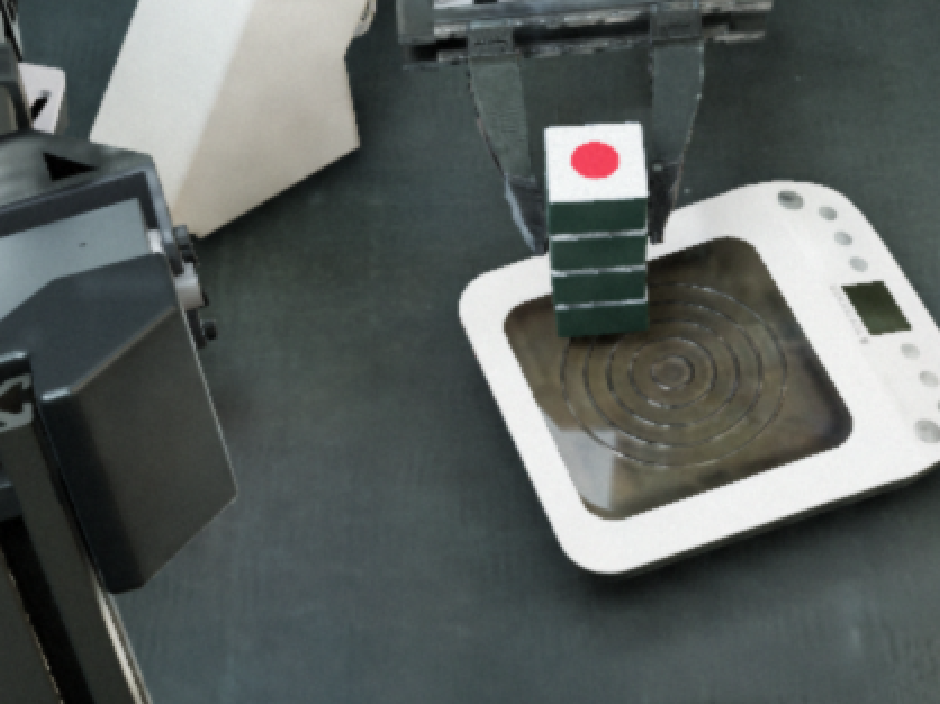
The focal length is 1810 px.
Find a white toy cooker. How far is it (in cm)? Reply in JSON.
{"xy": [655, 423], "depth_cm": 73.1}
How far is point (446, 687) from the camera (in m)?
0.721
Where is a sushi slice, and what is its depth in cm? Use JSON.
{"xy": [561, 250], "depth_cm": 69.9}
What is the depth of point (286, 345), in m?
0.820
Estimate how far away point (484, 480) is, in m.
0.768
